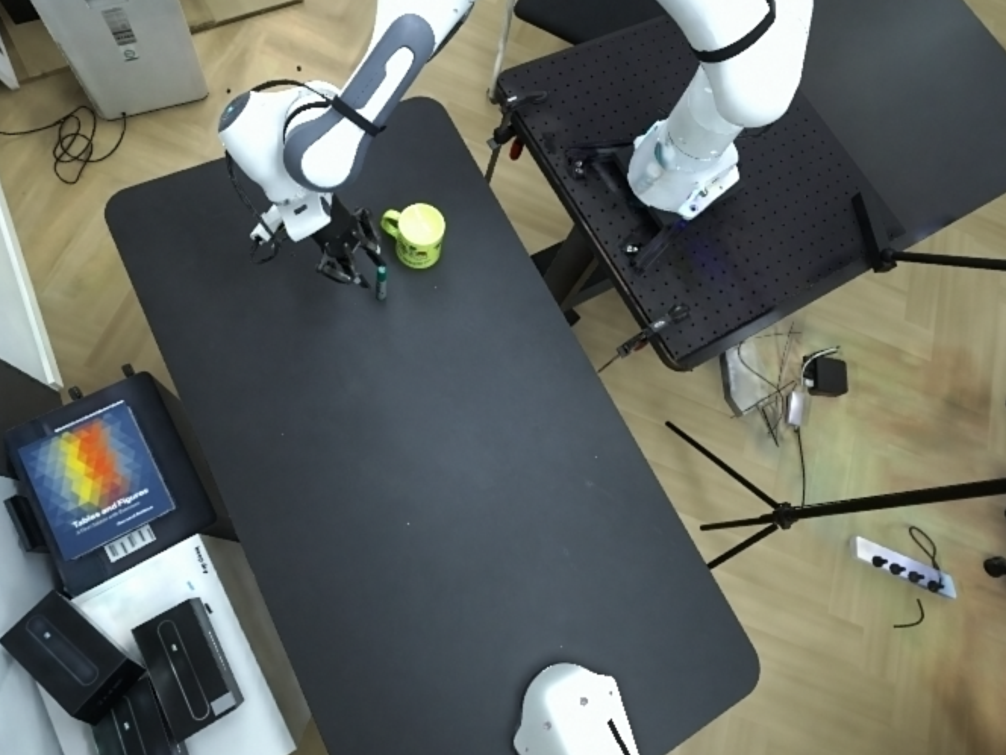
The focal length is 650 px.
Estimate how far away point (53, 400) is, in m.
1.71
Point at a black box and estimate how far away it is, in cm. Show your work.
Position in the image: (79, 667)
Endpoints: (25, 615), (118, 700)
Size in the image = √((118 − 25)² + (700 − 615)²) = 126 px
Physical size ≈ 21.3 cm
Depth = focal length × physical size / size in the image = 650 × 21.3 / 126 = 109.9 cm
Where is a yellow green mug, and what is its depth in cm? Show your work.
Position in the image: (426, 249)
Endpoints: (405, 209), (434, 263)
Size in the image = √((434 − 405)² + (263 − 209)²) = 61 px
Physical size ≈ 12.0 cm
Depth = focal length × physical size / size in the image = 650 × 12.0 / 61 = 127.9 cm
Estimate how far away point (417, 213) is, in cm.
117.5
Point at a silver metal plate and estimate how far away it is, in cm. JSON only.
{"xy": [584, 740], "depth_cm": 101.9}
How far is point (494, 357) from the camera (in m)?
1.21
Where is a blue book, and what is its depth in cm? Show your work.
Position in the image: (121, 479)
Endpoints: (71, 424), (123, 536)
Size in the image = √((123 − 71)² + (536 − 424)²) = 123 px
Physical size ≈ 24.3 cm
Depth = focal length × physical size / size in the image = 650 × 24.3 / 123 = 128.4 cm
